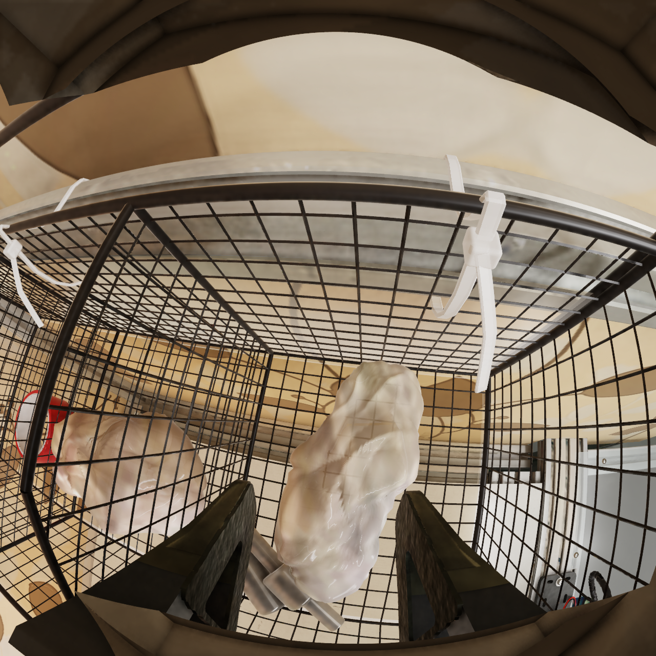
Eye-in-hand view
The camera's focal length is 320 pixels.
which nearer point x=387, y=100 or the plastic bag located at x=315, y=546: point x=387, y=100
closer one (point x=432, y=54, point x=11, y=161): point x=432, y=54
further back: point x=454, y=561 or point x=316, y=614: point x=316, y=614
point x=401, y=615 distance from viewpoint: 67 mm
